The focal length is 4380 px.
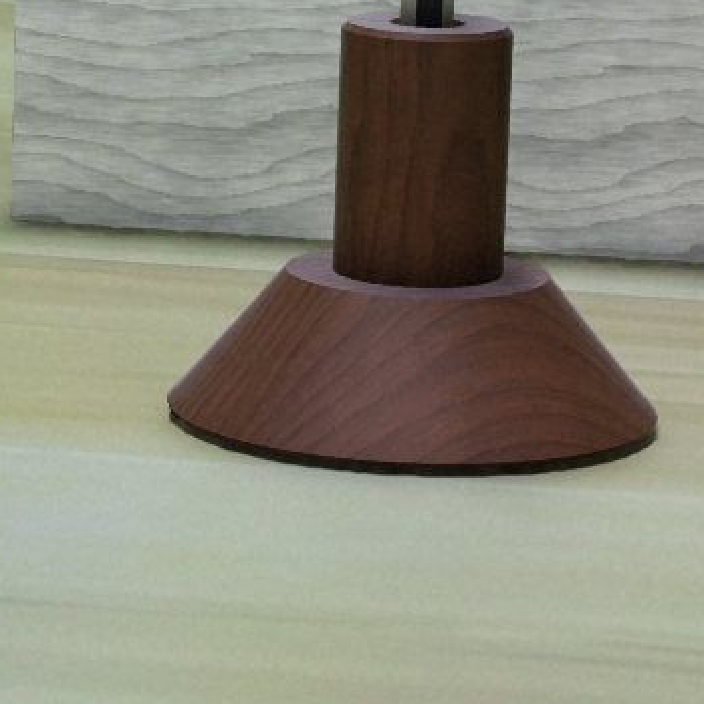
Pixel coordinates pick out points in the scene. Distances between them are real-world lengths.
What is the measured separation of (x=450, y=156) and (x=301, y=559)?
0.285ft

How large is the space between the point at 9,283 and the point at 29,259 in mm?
22

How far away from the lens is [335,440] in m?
0.634

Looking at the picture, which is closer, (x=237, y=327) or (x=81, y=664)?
(x=81, y=664)

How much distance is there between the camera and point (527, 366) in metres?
0.643

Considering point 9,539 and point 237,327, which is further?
point 237,327

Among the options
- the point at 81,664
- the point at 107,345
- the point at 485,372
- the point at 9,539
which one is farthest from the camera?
the point at 107,345

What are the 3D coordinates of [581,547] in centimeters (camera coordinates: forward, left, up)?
(59.6, -3.1, -2.7)

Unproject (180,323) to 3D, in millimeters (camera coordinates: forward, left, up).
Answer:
(729, 29, 5)

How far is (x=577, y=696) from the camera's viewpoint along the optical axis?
20.74 inches

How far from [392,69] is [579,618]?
0.377 ft

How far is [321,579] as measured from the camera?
57.4cm

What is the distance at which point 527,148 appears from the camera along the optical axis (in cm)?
79.2

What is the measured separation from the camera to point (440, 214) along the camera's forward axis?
0.648m

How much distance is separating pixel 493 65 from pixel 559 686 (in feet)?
0.470

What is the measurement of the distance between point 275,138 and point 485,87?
155 mm

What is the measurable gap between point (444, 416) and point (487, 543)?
4.2 centimetres

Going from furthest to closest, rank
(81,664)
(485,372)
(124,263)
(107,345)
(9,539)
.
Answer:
(124,263), (107,345), (485,372), (9,539), (81,664)

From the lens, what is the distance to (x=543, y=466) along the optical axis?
0.640 m

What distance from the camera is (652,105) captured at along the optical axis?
787mm

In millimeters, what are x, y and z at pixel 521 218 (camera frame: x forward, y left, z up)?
(795, -31, 24)

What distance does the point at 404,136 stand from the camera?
646 mm
